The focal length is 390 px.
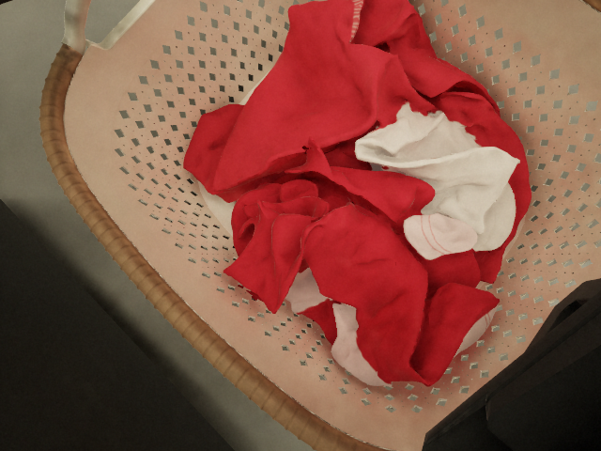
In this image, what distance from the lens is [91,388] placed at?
233mm

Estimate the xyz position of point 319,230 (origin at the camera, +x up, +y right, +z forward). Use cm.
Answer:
(-0.3, 1.0, 21.1)

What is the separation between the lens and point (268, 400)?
164 millimetres

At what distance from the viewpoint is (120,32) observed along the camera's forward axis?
22.6cm

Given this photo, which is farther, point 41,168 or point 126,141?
point 41,168

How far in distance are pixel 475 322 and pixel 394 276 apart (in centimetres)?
5.1

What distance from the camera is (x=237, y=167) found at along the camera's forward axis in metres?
0.28

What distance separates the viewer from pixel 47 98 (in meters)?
0.21

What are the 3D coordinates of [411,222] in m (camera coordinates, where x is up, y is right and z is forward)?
(0.002, 0.065, 0.226)

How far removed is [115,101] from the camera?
245mm

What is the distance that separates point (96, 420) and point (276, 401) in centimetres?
12.0

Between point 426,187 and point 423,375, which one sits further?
point 426,187

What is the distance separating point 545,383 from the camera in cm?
6.3

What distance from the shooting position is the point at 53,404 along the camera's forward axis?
204 millimetres

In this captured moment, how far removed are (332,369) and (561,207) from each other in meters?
0.18

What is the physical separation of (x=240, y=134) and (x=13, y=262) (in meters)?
0.19

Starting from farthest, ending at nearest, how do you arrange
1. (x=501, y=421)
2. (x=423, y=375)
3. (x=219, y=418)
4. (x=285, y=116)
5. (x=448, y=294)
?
(x=219, y=418), (x=285, y=116), (x=448, y=294), (x=423, y=375), (x=501, y=421)
